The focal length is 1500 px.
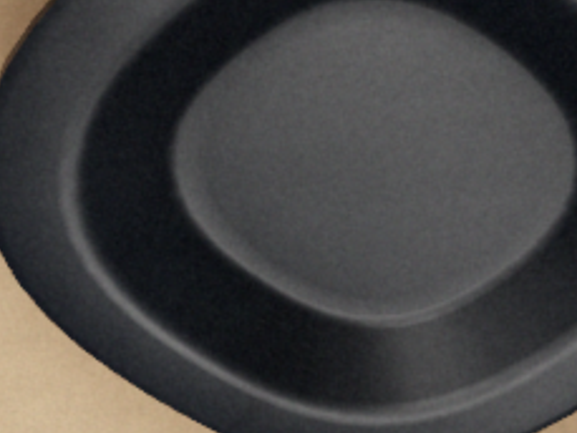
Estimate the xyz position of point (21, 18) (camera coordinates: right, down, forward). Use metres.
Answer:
(-0.025, -0.019, 0.145)

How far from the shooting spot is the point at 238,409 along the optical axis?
0.470 feet

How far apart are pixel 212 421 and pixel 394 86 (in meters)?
0.038

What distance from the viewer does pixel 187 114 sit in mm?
133

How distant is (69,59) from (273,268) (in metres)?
0.029

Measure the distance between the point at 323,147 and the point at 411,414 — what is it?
0.028 metres

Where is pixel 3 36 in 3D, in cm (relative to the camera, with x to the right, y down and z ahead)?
(-2.7, -1.7, 14.6)

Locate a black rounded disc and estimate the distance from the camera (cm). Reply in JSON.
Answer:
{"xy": [394, 149], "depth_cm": 13.4}

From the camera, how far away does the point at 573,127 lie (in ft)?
0.431

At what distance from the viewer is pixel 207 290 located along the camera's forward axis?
140 mm

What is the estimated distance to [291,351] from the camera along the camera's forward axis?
14.3 cm

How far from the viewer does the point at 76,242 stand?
0.440ft

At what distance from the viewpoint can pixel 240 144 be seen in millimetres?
134

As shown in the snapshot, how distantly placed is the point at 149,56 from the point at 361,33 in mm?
18

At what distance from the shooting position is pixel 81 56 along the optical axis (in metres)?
0.125
